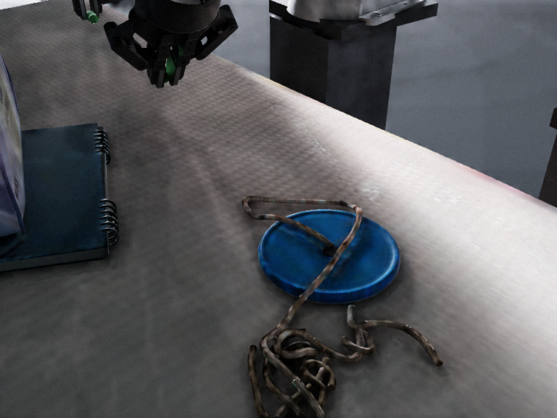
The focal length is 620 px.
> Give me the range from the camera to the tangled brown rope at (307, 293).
16.7 inches
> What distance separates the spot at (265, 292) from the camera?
17.4 inches
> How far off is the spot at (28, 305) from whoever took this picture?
16.9 inches
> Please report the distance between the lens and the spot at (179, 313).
16.7 inches
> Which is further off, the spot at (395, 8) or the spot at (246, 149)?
the spot at (395, 8)
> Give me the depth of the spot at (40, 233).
18.6 inches
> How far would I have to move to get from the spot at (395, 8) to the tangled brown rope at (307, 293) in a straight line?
25.4 inches
